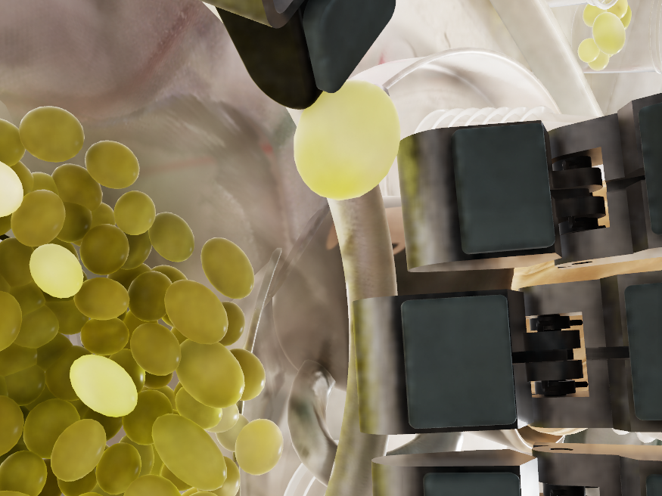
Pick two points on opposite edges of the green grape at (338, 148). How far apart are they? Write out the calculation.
Real span ≈ 2.2 cm
Endpoints: (305, 182), (390, 98)
Span in pixels = √((390 − 305)² + (182 − 98)²) = 120 px
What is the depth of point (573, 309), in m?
0.11
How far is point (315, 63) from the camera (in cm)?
9.9
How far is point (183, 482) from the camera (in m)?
0.21
